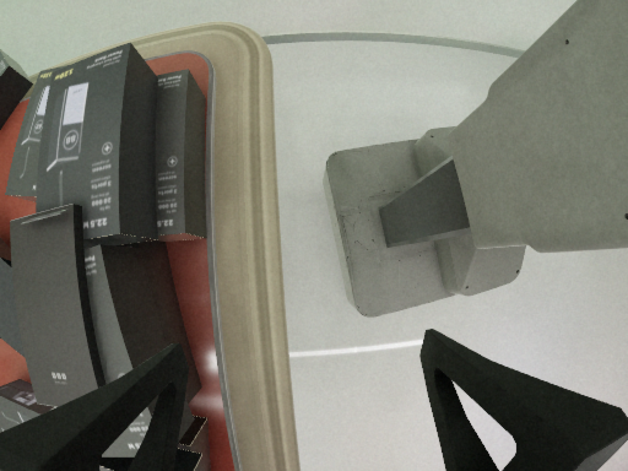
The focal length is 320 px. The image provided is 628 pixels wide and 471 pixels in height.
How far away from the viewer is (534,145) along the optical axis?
0.787ft

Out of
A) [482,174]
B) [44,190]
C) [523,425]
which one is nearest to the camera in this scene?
[523,425]

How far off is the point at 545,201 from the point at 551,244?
0.132ft

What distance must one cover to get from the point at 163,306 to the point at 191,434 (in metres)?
0.148

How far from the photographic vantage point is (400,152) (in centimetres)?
94.4

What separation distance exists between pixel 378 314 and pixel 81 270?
0.814 m

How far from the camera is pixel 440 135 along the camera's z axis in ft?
2.710

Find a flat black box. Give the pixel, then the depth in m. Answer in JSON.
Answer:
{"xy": [34, 258], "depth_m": 0.198}

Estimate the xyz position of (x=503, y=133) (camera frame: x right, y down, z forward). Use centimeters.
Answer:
(19.4, -10.5, 28.1)

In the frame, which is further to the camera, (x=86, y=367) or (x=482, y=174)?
(x=482, y=174)

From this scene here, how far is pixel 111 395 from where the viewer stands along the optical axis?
0.064 meters

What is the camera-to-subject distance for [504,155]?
28.9 centimetres

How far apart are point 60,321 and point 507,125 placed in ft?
1.440

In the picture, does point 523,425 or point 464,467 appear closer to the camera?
point 523,425

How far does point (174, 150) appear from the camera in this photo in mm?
291

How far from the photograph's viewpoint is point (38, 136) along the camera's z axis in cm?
28.8

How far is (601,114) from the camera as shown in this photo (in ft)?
0.504

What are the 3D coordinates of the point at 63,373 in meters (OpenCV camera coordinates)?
(-0.204, 0.112, 0.191)
